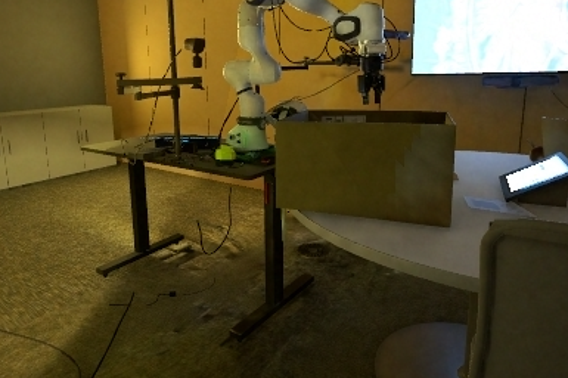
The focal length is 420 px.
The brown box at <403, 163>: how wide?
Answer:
Maybe 46.1 cm.
